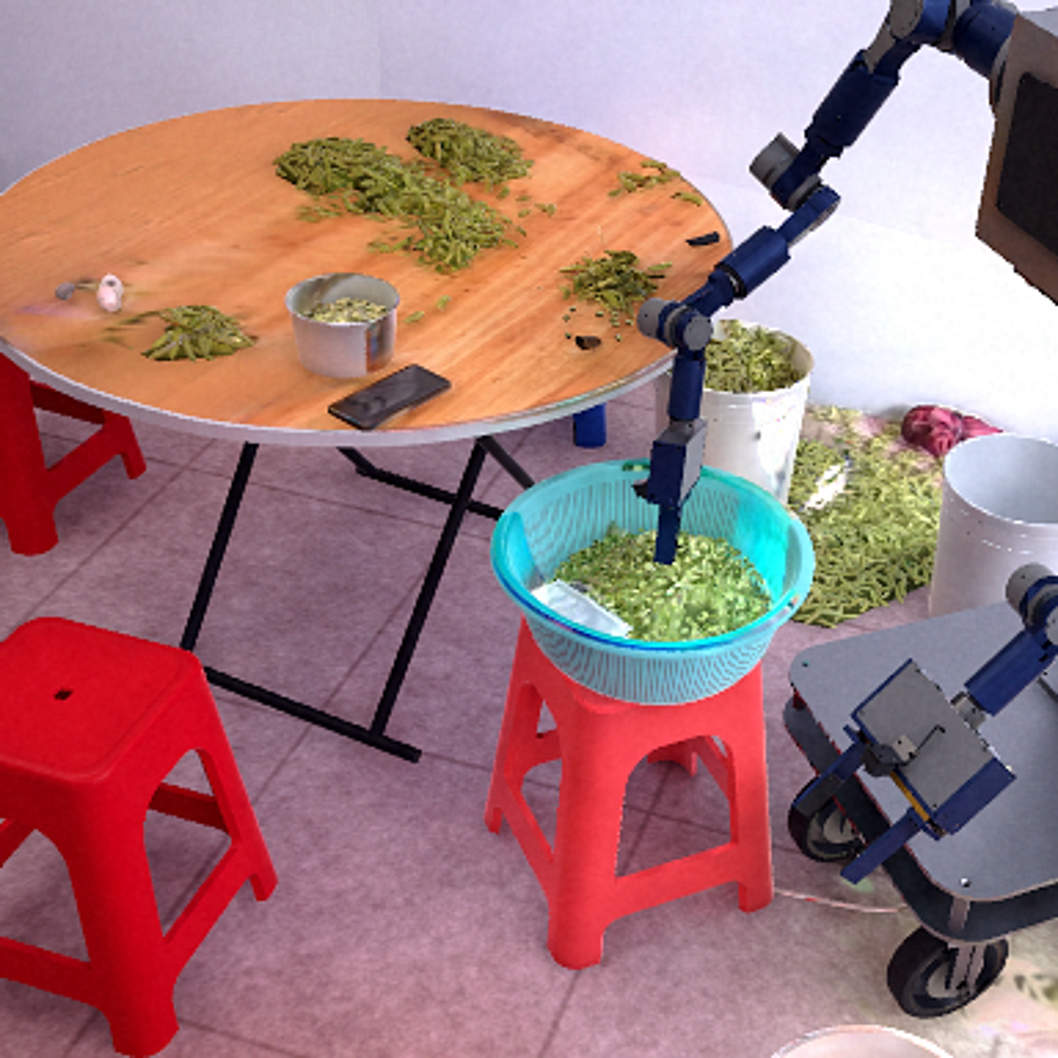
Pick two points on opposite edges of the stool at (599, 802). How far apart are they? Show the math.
True size ≈ 43.6 cm
Opposite edges: (490, 781), (771, 835)
Apparent size = √((771 - 490)² + (835 - 781)²) = 286 px
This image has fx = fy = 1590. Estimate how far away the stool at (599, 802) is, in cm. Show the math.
Depth = focal length · true size / apparent size = 1590 · 43.6 / 286 = 242.4 cm
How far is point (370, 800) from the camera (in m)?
2.522
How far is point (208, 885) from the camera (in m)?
2.181
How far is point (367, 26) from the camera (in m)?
3.416
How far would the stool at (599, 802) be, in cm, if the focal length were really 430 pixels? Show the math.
Depth = focal length · true size / apparent size = 430 · 43.6 / 286 = 65.6 cm
